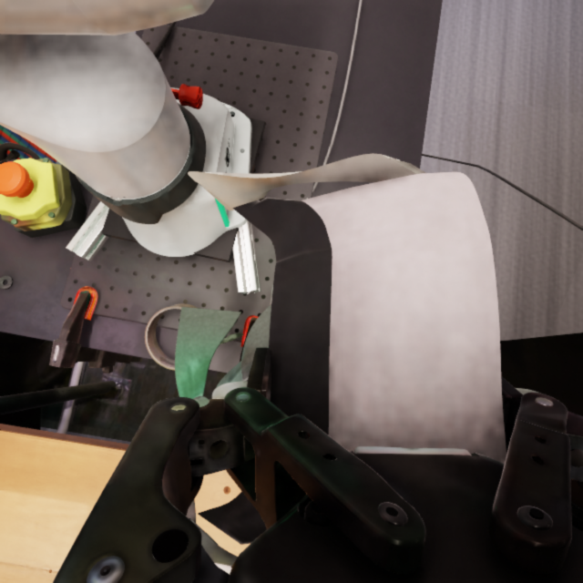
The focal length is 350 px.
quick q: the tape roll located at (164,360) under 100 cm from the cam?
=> yes
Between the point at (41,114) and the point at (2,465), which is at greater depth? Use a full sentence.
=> Seen from the camera, of the point at (41,114) and the point at (2,465) the further one is the point at (2,465).
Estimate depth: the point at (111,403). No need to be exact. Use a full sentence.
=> The point at (111,403) lies at roughly 128 cm from the camera.
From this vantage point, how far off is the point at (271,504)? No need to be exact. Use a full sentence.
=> From the lens, the point at (271,504) is about 9 cm away.
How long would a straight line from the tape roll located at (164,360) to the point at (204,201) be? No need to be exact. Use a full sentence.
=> The distance from the tape roll located at (164,360) to the point at (204,201) is 21 cm.
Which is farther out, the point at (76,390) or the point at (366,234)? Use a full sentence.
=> Between the point at (76,390) and the point at (366,234), the object deeper in the scene is the point at (76,390).
